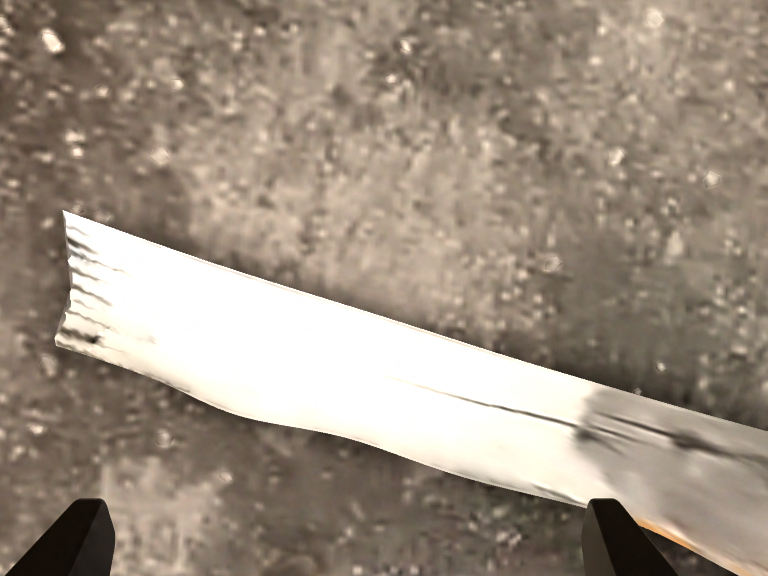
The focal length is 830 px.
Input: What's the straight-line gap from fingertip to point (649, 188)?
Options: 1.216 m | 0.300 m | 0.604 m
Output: 0.300 m
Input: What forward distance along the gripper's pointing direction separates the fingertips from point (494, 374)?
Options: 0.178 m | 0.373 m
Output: 0.178 m
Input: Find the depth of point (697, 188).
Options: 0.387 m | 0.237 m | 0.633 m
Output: 0.387 m
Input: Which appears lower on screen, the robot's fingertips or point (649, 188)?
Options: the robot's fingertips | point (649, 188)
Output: the robot's fingertips
